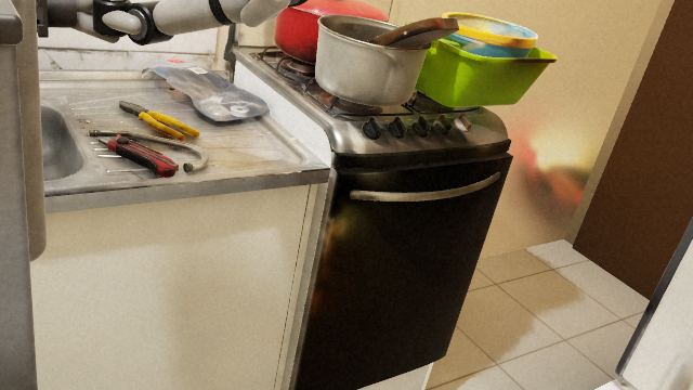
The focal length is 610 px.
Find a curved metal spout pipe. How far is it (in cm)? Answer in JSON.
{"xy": [114, 133], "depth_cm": 113.1}
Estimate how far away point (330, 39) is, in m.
1.190
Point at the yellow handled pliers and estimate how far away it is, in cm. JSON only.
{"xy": [131, 106], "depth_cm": 125.4}
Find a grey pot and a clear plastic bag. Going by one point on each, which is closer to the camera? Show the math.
Grey pot: at (391, 83), depth ~ 120.3 cm
Clear plastic bag: at (203, 87), depth ~ 139.6 cm
Comparison: 120.3 < 139.6
Closer: grey pot
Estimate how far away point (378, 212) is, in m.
1.268
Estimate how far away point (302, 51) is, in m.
1.395
